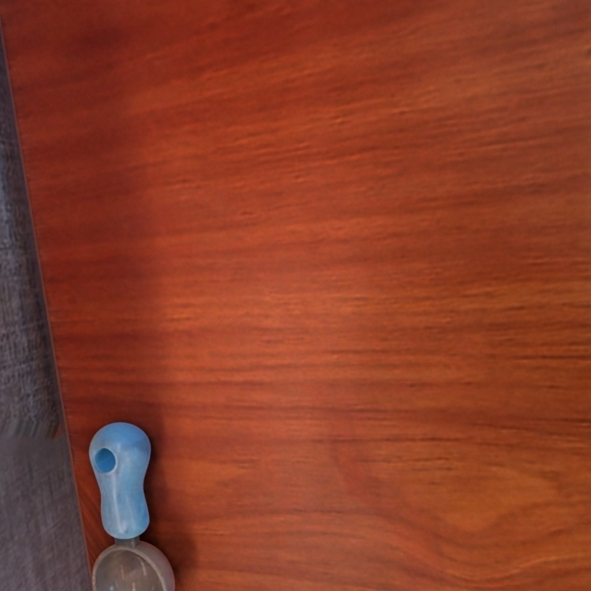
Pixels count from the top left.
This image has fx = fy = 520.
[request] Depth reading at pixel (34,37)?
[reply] approximately 197 mm
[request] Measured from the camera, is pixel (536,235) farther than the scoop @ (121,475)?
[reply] no
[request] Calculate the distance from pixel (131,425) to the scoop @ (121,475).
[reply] approximately 19 mm
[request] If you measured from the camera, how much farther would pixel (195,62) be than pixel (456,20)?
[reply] approximately 24 mm
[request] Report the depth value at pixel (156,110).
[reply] approximately 189 mm
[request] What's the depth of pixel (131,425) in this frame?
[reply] approximately 204 mm
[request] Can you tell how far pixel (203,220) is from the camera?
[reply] approximately 190 mm
